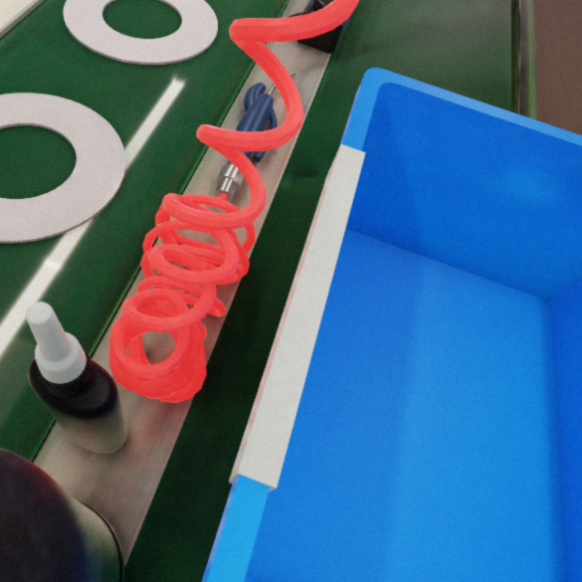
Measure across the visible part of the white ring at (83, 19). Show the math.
Physical size ~ 19.7 cm
Edges: (64, 20), (216, 20)
Size in the image = 216 - 64 = 152 px
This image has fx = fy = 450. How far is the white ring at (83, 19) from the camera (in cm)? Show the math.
Distance from the camera = focal length * physical size / size in the image = 450 * 19.7 / 152 = 58.3 cm
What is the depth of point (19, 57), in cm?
52.3
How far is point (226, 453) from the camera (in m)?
0.33
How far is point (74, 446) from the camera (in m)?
0.32
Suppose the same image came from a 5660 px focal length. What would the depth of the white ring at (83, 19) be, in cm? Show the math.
Distance from the camera = focal length * physical size / size in the image = 5660 * 19.7 / 152 = 733.6 cm
